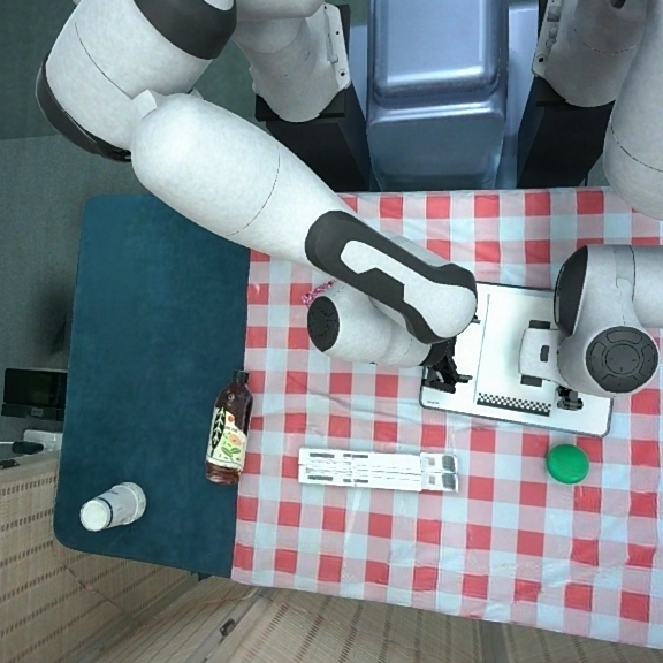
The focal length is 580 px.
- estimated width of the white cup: 6.4 centimetres
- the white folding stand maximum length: 27.4 centimetres
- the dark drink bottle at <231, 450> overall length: 18.0 centimetres
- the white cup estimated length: 10.9 centimetres
